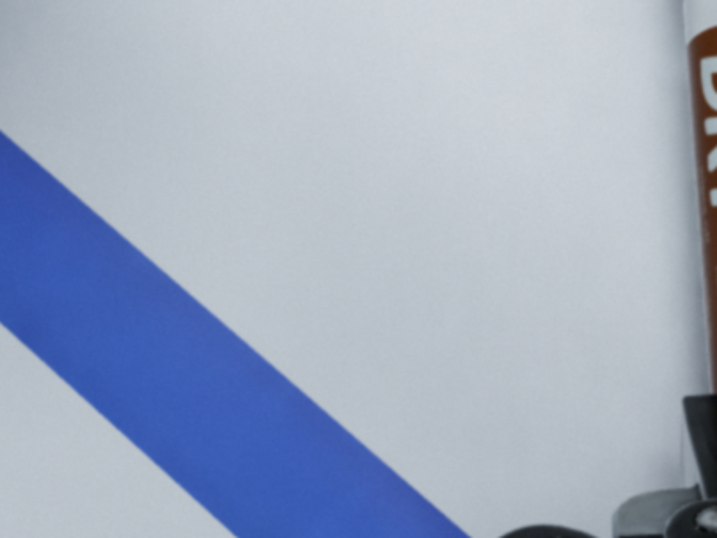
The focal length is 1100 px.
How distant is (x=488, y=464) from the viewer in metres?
0.179

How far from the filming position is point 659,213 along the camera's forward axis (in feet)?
0.611

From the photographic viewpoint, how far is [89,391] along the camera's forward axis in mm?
196

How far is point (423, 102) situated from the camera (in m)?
0.202

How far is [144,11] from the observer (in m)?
0.218

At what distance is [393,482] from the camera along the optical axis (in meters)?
0.181

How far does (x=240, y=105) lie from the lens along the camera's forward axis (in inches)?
8.19

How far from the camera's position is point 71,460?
19.3 centimetres
